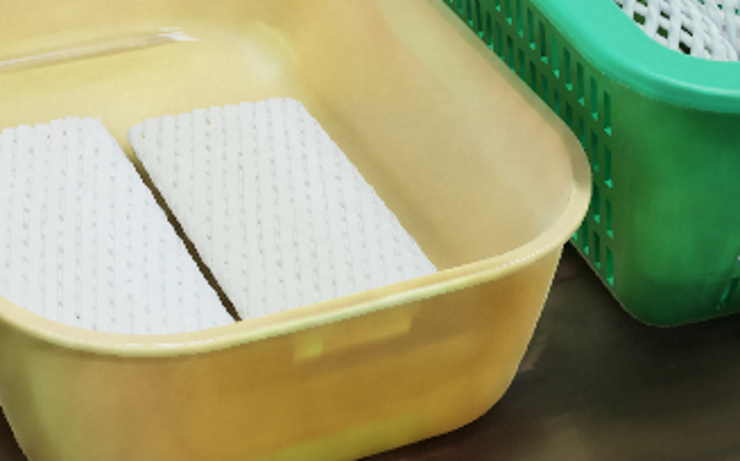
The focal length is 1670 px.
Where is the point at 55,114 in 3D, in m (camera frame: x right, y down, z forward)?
(-0.102, -0.038, 0.541)

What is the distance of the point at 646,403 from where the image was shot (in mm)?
450

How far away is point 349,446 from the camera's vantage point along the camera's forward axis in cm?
40.9

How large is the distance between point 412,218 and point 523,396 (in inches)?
2.95

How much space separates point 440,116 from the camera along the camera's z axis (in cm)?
48.3

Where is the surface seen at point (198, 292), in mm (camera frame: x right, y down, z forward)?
(-47, 17, 457)

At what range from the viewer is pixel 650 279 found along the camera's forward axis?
456mm

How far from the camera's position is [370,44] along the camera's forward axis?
0.516 m

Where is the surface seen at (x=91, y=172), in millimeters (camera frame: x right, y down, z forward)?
(-83, -17, 497)

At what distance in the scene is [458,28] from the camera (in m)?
0.471

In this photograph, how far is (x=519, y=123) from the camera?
0.446 meters

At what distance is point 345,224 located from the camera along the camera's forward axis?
19.13 inches

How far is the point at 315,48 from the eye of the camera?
1.794 ft
